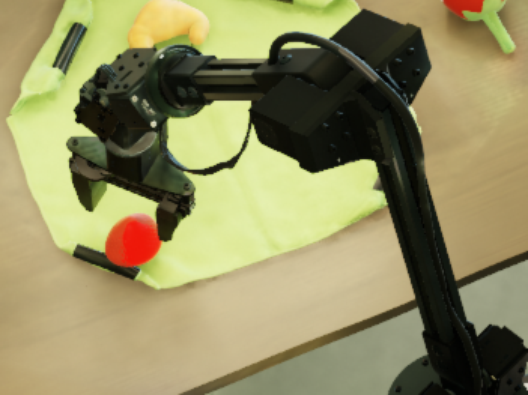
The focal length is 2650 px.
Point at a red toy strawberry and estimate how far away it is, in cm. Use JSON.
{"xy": [133, 236], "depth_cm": 194.8}
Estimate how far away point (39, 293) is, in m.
1.973
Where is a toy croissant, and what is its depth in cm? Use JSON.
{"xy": [145, 27], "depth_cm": 208.0}
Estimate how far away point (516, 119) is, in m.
2.046
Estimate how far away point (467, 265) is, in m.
1.974
